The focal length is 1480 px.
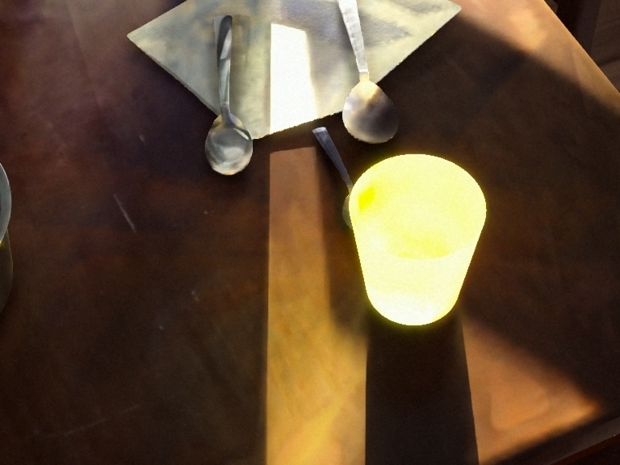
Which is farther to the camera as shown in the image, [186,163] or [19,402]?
[186,163]

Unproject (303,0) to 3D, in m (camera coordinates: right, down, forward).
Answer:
(-0.005, -0.172, 1.103)

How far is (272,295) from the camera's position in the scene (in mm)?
952

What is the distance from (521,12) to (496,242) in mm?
217

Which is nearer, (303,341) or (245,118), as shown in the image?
(303,341)

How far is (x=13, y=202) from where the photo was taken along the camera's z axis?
1002 mm

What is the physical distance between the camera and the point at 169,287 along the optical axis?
957 millimetres

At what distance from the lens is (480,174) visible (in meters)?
1.009

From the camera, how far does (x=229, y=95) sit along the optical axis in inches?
41.48

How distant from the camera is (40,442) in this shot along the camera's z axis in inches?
35.00

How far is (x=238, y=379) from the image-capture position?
914mm

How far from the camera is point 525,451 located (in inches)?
34.63

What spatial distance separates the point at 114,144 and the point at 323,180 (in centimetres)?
14.9

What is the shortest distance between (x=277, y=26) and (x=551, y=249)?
0.905 ft

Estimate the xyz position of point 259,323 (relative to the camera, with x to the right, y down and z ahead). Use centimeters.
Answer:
(-3.2, 5.7, 93.9)

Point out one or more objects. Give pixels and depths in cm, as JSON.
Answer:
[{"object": "silver utensil", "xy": [374, 115], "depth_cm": 104.0}, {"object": "spoon", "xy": [226, 152], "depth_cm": 102.3}]

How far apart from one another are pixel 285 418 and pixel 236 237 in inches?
5.58

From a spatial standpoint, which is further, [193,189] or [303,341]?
[193,189]
